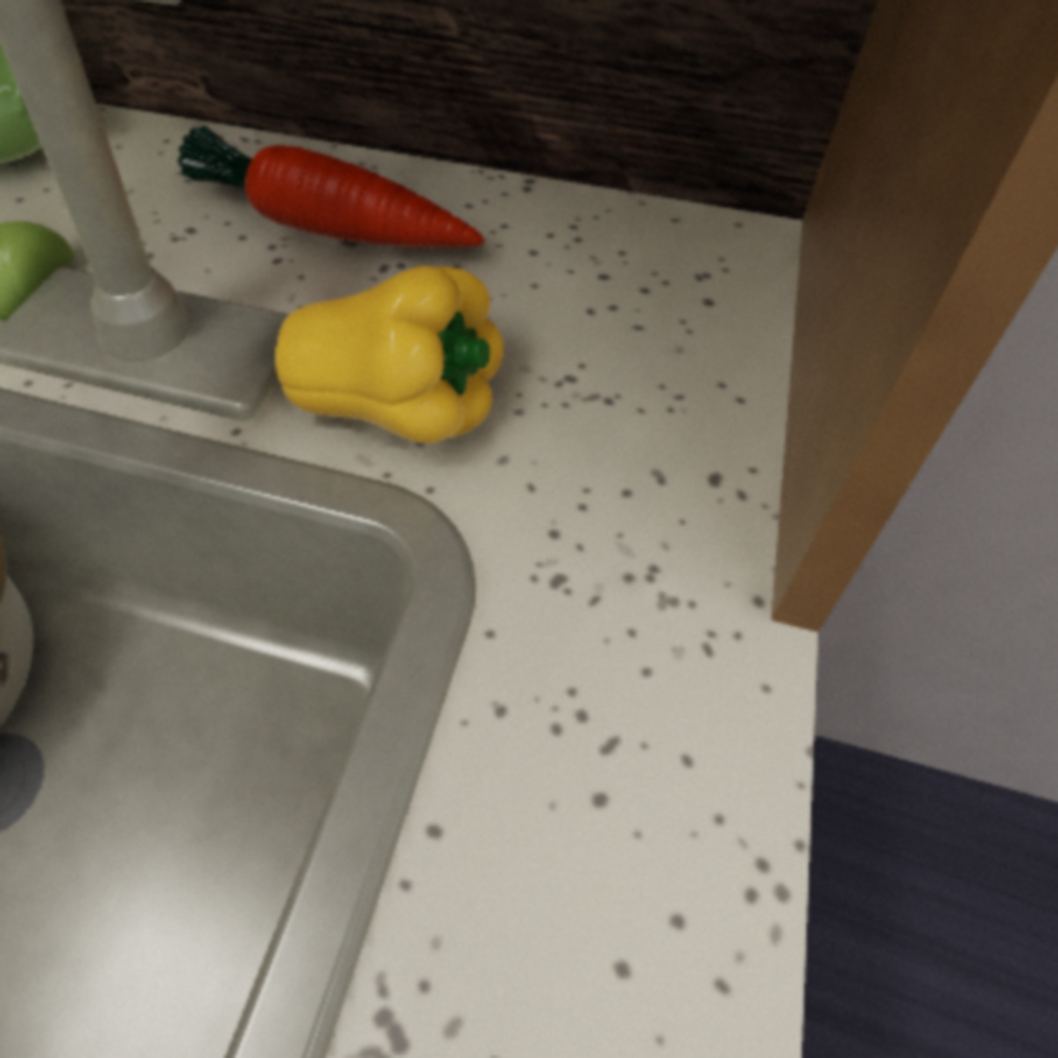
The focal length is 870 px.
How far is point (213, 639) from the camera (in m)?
0.298
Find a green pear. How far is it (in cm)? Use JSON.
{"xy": [8, 264], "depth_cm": 30.2}
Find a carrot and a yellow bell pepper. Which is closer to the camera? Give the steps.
Carrot: at (308, 203), depth ≈ 32.0 cm
Yellow bell pepper: at (401, 357), depth ≈ 23.3 cm
Compare the depths: 23.3 < 32.0
Answer: yellow bell pepper
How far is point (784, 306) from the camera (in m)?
0.312
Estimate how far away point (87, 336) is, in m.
0.291
